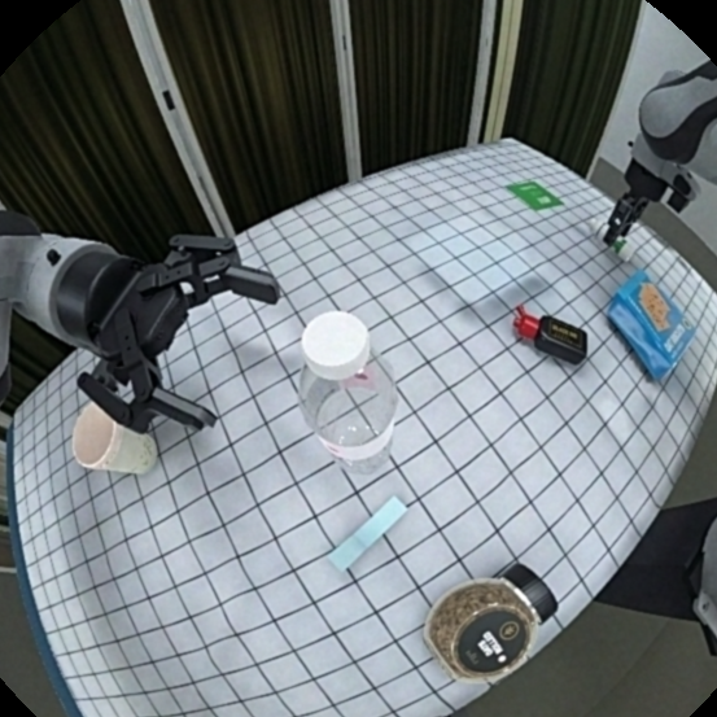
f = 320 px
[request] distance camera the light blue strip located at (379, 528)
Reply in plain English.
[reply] In this image, the depth of the light blue strip located at (379, 528) is roughly 0.28 m.
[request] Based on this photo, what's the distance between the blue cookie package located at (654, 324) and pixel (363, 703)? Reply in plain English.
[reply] Between the blue cookie package located at (654, 324) and pixel (363, 703), the distance is 0.58 m.
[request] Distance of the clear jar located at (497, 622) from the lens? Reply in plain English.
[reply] In camera coordinates, the clear jar located at (497, 622) has a depth of 0.17 m.
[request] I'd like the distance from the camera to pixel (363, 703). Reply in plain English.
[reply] Pixel (363, 703) has a depth from the camera of 0.19 m.
